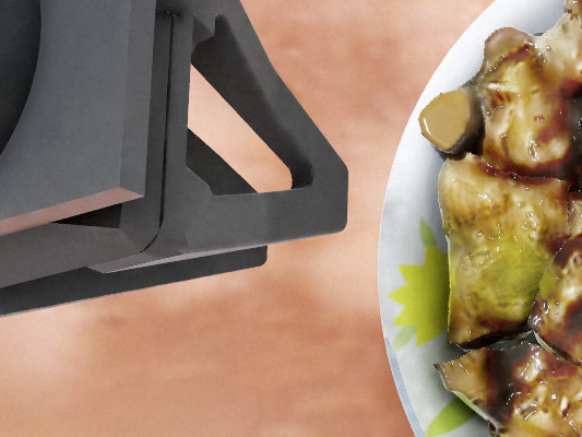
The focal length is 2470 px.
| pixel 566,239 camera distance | 541 mm |
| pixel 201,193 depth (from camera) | 453 mm |
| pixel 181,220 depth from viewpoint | 444 mm |
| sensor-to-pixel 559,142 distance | 538 mm |
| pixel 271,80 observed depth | 493 mm |
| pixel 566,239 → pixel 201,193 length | 117 mm |
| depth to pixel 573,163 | 539 mm |
